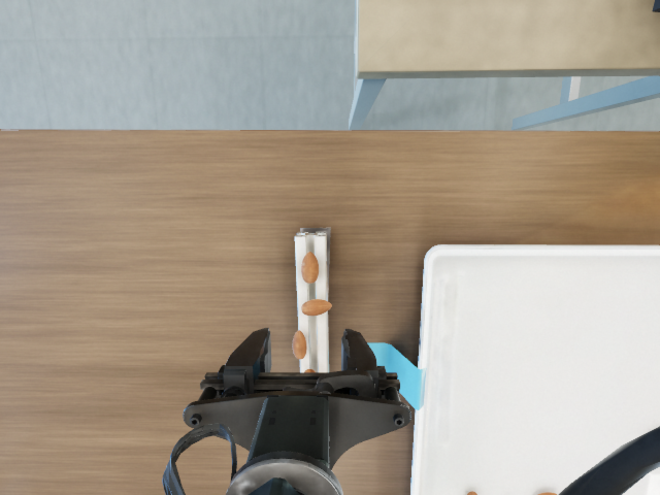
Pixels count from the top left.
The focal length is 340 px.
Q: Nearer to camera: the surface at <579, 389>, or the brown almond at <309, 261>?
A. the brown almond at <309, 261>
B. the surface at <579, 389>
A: A
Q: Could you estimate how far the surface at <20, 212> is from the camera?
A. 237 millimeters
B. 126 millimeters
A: A
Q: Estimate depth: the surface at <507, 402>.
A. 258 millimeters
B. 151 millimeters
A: A
